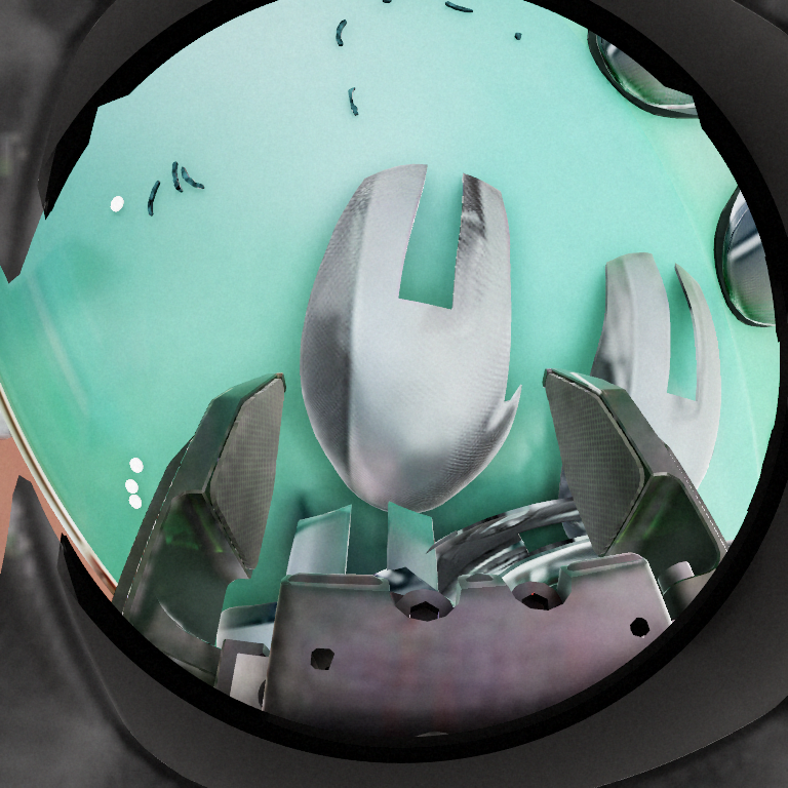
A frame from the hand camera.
Q1. how much to nudge the hand left or right for pixel (753, 282)
A1. That's 13.4 centimetres to the right.

Q2. The gripper tips — how far from pixel (375, 292)?
A2. Around 2.7 centimetres, I'd say.

Q3. How far do I need to slide sideways to line up with pixel (753, 321)?
A3. That's 14.5 centimetres to the right.

Q4. How much distance separates the camera from pixel (753, 321)?
A4. Approximately 12.2 centimetres.

Q5. What's the camera depth reading for pixel (753, 282)?
A5. The depth is 11.1 centimetres.

